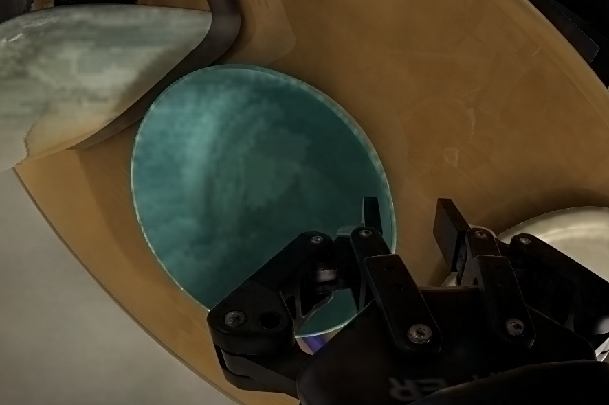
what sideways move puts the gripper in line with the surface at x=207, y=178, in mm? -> I'd say 138 mm left.
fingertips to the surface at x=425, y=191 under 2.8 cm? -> No
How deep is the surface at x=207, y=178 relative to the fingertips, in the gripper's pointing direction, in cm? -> Roughly 6.7 cm ahead of the tips.
